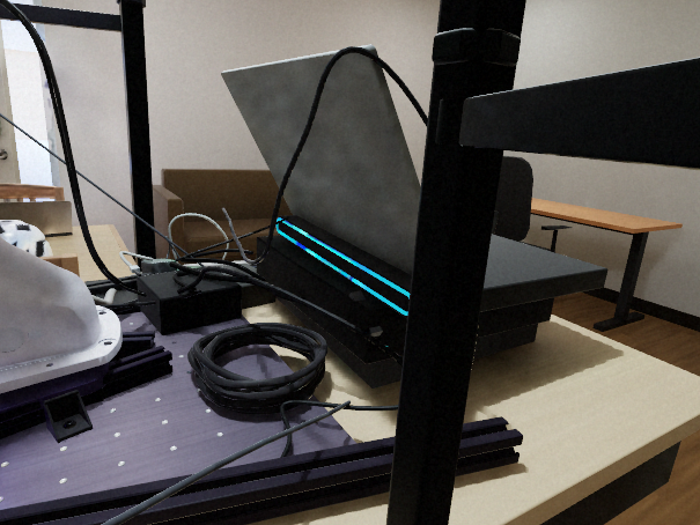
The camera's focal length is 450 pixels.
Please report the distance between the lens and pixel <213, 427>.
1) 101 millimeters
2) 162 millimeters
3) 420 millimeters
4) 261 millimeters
3
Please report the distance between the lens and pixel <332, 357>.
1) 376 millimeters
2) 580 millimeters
2
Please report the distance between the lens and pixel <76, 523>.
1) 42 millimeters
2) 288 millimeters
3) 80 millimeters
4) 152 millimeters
2
